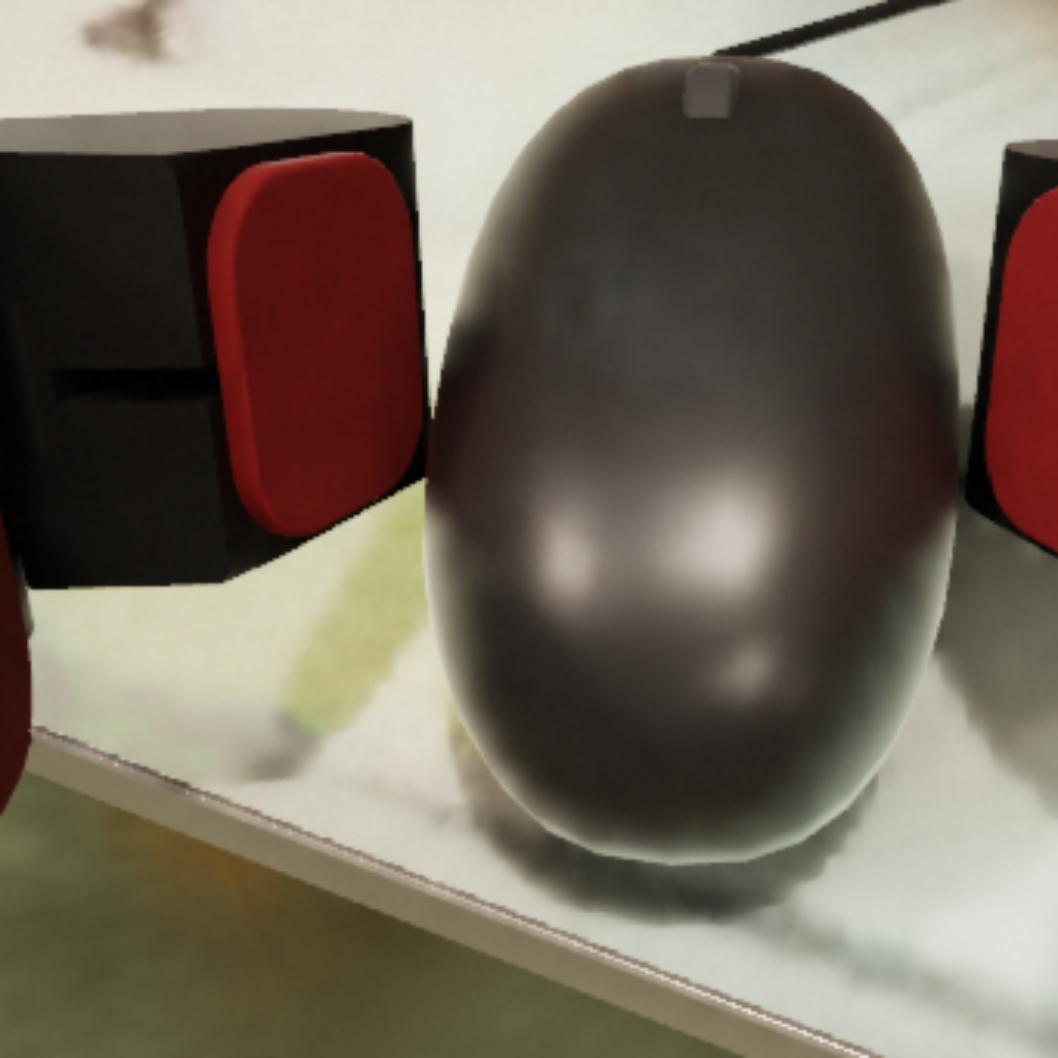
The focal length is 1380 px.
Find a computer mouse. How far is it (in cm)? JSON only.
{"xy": [628, 473], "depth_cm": 12.8}
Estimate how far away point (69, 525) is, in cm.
12.4
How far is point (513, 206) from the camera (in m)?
0.153
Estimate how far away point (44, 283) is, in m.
0.115
